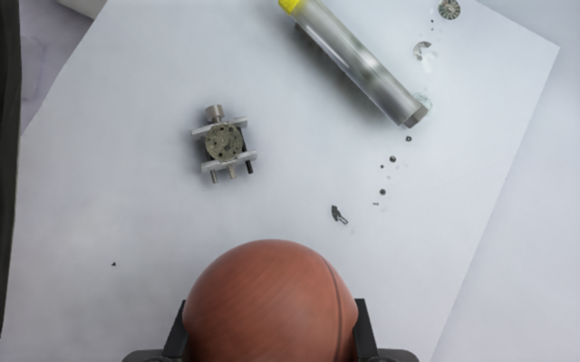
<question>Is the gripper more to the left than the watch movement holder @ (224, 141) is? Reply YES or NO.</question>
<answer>NO</answer>
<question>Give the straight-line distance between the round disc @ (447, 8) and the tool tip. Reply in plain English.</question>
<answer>The gap from the gripper tips to the round disc @ (447, 8) is around 18 centimeters.</answer>
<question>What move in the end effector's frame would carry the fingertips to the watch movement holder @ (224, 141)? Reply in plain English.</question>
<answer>Measured from the fingertips in the gripper's own frame, the watch movement holder @ (224, 141) lies 2 centimeters left, 6 centimeters up and 6 centimeters forward.</answer>
